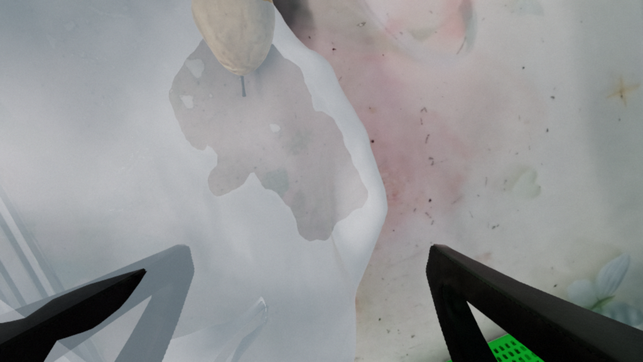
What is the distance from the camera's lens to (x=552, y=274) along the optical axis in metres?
0.32

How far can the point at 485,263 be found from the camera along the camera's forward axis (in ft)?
1.02

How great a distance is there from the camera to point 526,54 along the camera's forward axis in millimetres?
270

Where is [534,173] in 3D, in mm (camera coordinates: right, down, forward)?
(238, -8, 293)

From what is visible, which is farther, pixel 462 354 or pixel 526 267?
pixel 526 267

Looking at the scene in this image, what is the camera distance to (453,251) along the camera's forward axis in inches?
3.29

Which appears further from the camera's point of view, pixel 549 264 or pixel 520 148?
pixel 549 264

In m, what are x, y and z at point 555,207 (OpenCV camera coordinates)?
(0.268, 0.031, 0.300)

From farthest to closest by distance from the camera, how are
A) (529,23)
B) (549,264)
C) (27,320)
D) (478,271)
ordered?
(549,264) > (529,23) > (478,271) > (27,320)

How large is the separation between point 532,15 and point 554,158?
5.95 inches

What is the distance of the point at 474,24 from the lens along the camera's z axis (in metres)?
0.26

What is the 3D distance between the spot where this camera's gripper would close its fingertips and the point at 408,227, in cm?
23.4

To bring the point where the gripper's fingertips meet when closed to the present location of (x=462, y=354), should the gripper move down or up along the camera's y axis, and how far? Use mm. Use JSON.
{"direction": "down", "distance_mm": 20}

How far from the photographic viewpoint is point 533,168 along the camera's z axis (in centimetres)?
29.2

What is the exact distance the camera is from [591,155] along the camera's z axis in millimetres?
290

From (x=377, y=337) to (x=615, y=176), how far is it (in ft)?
1.08

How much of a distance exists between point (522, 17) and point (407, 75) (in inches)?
4.92

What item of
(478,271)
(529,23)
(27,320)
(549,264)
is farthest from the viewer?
(549,264)

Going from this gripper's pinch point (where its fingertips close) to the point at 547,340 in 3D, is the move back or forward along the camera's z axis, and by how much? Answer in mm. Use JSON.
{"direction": "back", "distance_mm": 49}

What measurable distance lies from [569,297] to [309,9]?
44.9 centimetres

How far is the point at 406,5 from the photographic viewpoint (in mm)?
261

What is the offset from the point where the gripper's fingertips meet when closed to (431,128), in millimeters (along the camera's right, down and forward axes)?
(123, -84, 188)

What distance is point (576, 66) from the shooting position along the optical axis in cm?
27.3

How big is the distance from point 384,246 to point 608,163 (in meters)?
0.26

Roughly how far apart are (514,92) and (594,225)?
7.32 inches

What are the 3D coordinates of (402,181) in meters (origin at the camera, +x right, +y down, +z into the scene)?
(0.091, 0.001, 0.293)

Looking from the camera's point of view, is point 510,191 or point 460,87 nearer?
point 460,87
